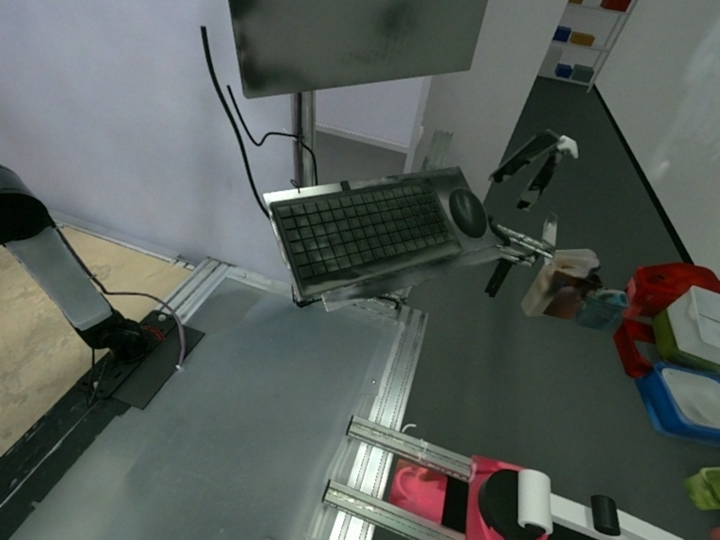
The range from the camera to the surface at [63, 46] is 655mm.
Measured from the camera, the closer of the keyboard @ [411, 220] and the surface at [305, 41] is the surface at [305, 41].
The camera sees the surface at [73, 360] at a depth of 690mm.
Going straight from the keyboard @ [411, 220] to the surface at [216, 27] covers 431mm.
